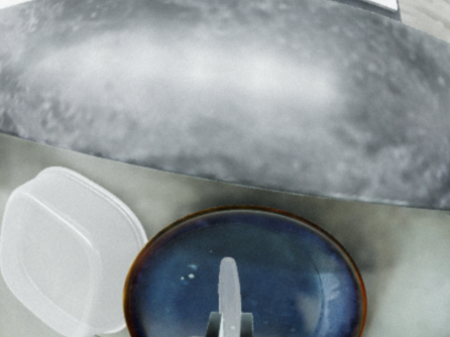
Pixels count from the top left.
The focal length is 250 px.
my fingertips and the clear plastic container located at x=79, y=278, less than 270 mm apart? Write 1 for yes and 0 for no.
1
